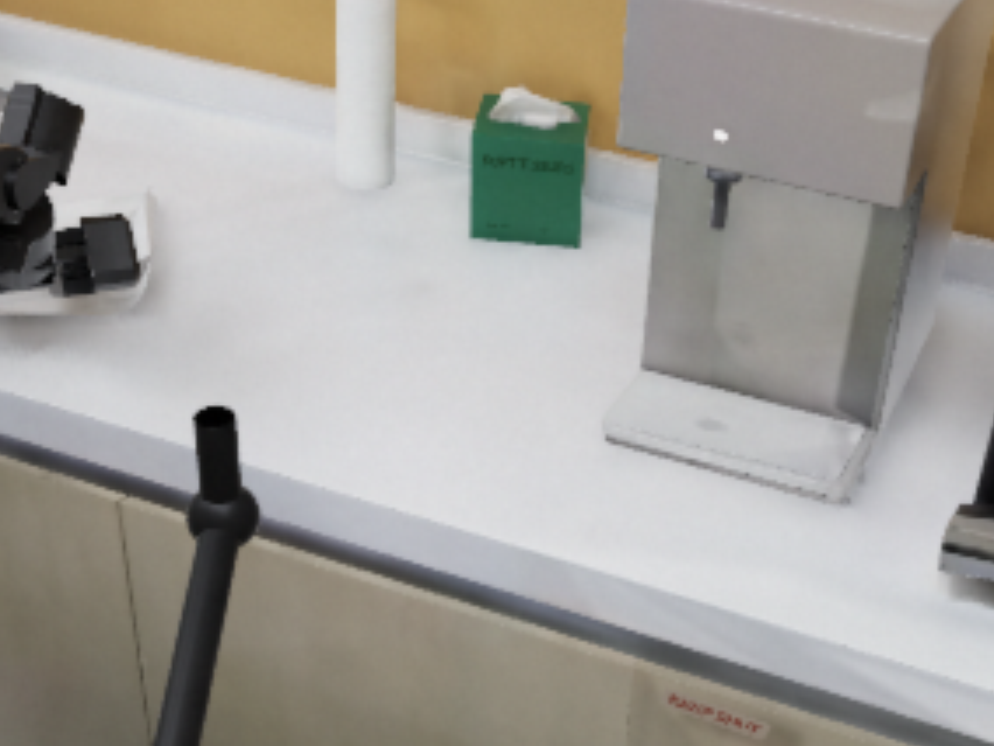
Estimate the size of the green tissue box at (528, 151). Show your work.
Real size ≈ 15.1 cm
Endpoints: (524, 244), (532, 95)
Size in the image = √((532 - 524)² + (244 - 95)²) = 149 px
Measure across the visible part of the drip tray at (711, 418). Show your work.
Real size ≈ 20.1 cm
Endpoints: (619, 394), (852, 455)
Size in the image = √((852 - 619)² + (455 - 394)²) = 241 px
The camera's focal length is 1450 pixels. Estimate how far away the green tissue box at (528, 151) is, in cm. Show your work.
Depth = focal length · real size / size in the image = 1450 · 15.1 / 149 = 146.9 cm
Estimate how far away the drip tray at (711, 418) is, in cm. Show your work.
Depth = focal length · real size / size in the image = 1450 · 20.1 / 241 = 120.9 cm
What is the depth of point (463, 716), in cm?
119.2
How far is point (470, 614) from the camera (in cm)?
113.6
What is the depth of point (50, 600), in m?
1.303
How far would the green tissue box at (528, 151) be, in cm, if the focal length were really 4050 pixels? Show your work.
Depth = focal length · real size / size in the image = 4050 · 15.1 / 149 = 410.4 cm
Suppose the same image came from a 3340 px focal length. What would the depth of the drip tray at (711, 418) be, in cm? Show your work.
Depth = focal length · real size / size in the image = 3340 · 20.1 / 241 = 278.6 cm
